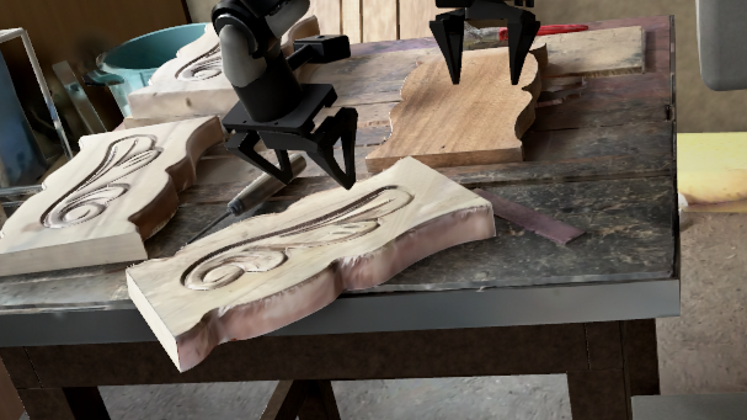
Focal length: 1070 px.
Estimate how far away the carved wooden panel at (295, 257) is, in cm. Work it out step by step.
Actual size ≈ 34.2 cm
Opposite edges: (147, 322), (461, 185)
Size in the image = √((461 - 147)² + (322 - 185)²) = 343 px
Depth = focal length · actual size / size in the image = 1070 · 34.2 / 343 = 106.7 cm
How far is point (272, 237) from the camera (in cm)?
109.3
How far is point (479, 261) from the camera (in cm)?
106.2
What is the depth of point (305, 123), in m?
0.995
